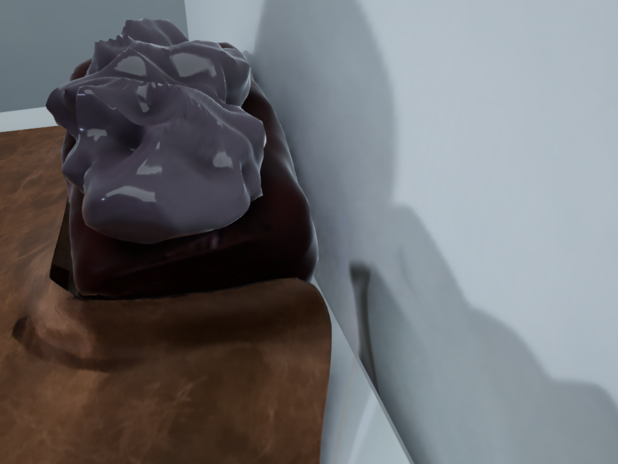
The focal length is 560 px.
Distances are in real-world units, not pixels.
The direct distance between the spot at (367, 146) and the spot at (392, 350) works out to 13 cm.
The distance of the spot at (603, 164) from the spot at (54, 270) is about 45 cm.
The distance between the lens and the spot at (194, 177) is 30 cm.
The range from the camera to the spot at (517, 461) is 25 cm.
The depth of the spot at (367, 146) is 33 cm.
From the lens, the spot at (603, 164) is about 17 cm away.
